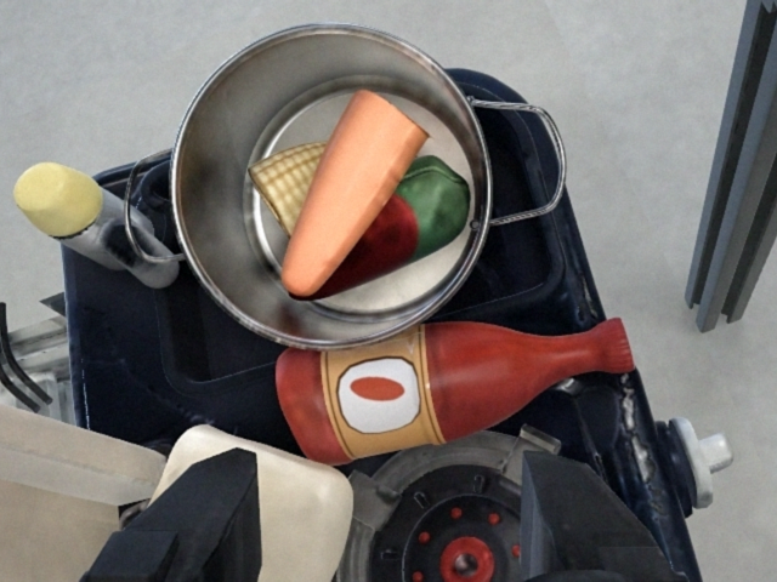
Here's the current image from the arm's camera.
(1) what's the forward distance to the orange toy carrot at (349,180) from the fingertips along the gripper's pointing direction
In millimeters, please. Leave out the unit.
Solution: 110
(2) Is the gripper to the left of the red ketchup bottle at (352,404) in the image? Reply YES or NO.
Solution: NO
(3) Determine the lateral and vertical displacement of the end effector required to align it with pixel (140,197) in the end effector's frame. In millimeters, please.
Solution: left by 98, up by 35
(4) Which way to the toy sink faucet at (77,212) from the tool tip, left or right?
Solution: left
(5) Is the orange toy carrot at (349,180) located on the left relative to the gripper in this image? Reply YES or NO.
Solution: YES
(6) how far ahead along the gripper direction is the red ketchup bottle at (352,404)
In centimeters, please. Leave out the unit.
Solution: 7.7
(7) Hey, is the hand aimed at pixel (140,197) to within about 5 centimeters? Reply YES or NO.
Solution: NO
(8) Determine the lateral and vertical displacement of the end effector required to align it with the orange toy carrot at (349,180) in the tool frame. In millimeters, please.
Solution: left by 15, up by 50
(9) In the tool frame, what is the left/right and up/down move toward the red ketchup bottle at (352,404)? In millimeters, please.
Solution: left by 13, down by 10
